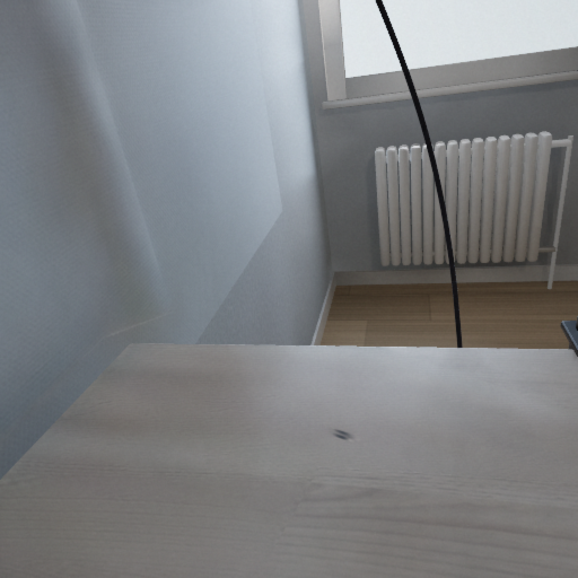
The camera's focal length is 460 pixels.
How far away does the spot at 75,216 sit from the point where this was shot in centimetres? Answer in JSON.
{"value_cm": 49.0}
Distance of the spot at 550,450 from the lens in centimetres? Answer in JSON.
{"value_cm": 30.5}
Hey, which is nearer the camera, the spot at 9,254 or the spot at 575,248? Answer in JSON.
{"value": "spot at 9,254"}
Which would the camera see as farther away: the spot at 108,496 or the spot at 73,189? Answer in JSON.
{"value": "spot at 73,189"}
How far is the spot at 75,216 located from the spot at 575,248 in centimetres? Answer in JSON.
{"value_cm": 185.7}
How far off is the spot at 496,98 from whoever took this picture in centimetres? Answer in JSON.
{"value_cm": 159.5}
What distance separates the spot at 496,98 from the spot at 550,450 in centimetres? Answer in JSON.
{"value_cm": 159.2}
